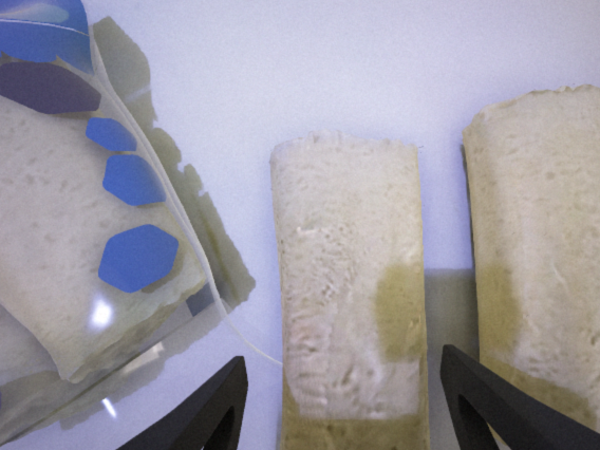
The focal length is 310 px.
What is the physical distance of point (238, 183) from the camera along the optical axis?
164mm

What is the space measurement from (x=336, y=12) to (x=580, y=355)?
195 mm

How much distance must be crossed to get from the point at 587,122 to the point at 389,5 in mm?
121

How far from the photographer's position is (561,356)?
9.4 centimetres

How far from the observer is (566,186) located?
100mm

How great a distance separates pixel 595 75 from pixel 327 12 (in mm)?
150

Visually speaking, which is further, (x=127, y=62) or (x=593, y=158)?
(x=127, y=62)

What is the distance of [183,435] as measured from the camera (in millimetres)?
68

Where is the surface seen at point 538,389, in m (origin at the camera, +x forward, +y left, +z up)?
(0.097, -0.082, -0.057)

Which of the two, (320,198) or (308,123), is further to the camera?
(308,123)

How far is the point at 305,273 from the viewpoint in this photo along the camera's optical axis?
11.6cm

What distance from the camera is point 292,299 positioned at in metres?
0.12

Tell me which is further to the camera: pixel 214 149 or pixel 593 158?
pixel 214 149

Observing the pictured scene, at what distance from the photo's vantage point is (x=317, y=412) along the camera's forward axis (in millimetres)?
105

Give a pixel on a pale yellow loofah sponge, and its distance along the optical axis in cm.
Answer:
(375,239), 11.2 cm

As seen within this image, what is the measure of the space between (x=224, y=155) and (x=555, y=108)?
0.15 m

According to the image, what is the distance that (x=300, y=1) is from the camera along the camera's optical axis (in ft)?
0.57

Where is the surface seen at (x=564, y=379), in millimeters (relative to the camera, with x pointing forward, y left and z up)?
(93, -88, -52)
